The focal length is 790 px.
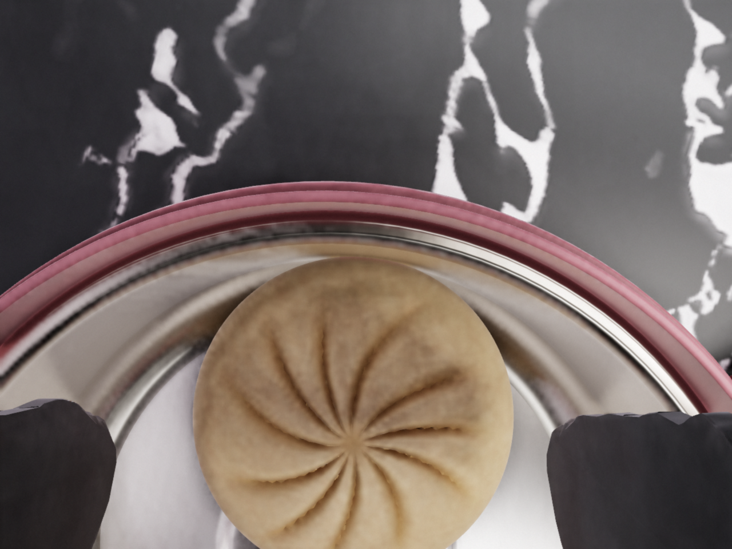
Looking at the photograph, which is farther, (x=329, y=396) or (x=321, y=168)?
(x=321, y=168)

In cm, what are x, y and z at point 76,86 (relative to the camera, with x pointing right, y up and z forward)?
(-6.2, 4.0, 16.9)

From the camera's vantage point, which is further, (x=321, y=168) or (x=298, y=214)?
(x=321, y=168)

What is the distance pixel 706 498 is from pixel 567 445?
39mm

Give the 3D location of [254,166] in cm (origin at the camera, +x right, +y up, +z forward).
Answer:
(-2.4, 2.3, 17.0)

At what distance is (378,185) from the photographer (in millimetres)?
110

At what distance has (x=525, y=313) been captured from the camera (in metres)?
0.143

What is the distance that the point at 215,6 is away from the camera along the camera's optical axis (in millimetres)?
169

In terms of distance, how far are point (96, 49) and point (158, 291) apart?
68mm

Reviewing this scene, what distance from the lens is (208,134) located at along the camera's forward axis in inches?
6.67

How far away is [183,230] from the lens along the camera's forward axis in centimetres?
11.5

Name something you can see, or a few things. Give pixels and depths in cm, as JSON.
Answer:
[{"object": "beige round bun", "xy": [320, 399], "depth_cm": 12.9}]

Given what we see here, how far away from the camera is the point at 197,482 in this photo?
0.546ft

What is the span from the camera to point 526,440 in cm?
16.6

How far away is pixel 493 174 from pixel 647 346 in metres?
0.064

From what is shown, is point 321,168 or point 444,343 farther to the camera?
point 321,168

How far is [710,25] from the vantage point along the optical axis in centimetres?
16.9
